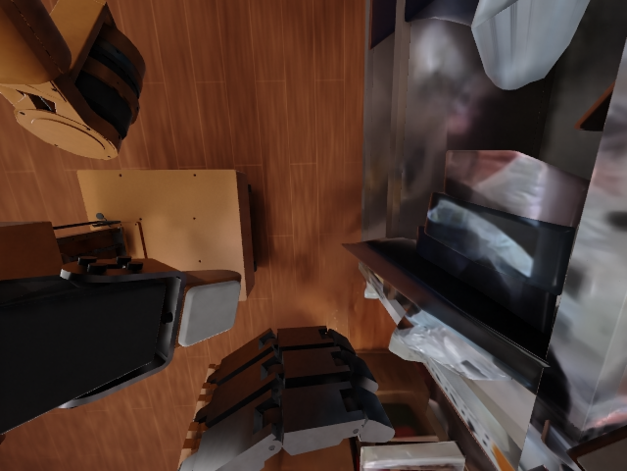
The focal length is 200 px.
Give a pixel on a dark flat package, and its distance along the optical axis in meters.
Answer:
(503, 289), 0.364 meters

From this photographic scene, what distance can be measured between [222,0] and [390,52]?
819 mm

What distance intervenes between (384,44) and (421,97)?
51.0 cm

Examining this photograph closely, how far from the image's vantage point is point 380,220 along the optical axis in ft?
3.572

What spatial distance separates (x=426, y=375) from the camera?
4.680 feet

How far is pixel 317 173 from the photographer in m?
1.112

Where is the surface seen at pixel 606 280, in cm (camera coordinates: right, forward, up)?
(30.3, 20.6, -4.6)

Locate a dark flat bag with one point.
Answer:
[451,305]

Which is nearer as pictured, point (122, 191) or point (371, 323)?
point (122, 191)

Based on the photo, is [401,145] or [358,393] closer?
[358,393]

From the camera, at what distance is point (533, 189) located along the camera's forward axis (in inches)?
12.22

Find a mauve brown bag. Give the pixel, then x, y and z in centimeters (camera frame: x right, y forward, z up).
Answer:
(552,199), at (34.9, 29.3, 5.2)

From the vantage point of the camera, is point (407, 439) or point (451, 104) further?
point (407, 439)

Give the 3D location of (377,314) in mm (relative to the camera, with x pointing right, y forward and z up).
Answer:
(420, 1310, -517)

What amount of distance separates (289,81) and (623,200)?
1185 mm

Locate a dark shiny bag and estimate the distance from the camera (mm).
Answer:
[504,245], 349 mm

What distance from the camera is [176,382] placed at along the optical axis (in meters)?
1.368

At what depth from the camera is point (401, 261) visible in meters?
0.483

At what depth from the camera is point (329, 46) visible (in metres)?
0.988

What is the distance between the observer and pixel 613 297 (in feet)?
0.663

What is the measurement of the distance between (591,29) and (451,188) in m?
0.724
